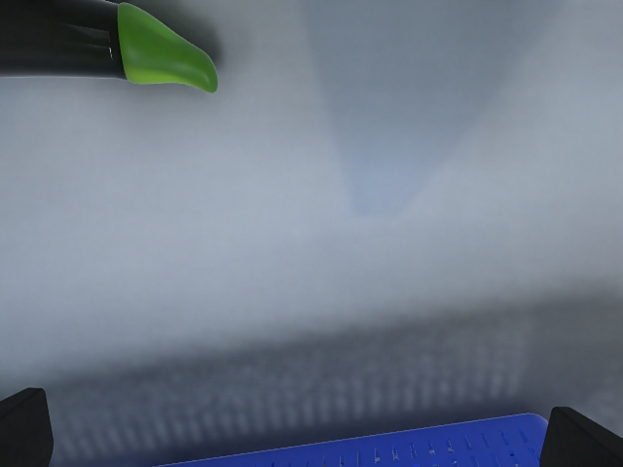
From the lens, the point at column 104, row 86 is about 23.1 cm away.
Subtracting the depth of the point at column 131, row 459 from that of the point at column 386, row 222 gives -5.6 cm.
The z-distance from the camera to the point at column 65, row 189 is 24.8 cm.
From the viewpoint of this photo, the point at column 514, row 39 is 22.1 cm away.
